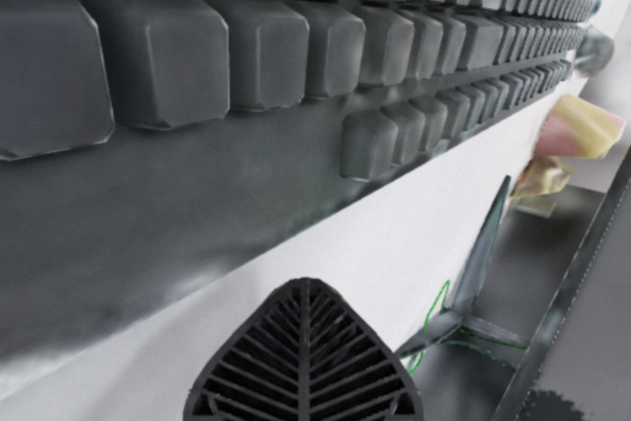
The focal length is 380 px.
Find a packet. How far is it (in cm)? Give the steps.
Location: (541, 168)
Opposite edges: (523, 171), (554, 192)
Size in the image = √((554 − 523)² + (192 − 171)²) = 37 px
Physical size ≈ 5.2 cm
Depth = focal length × physical size ÷ size in the image = 380 × 5.2 ÷ 37 = 53.4 cm
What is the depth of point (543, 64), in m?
0.28
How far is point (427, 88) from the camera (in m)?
0.14
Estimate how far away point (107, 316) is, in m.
0.07
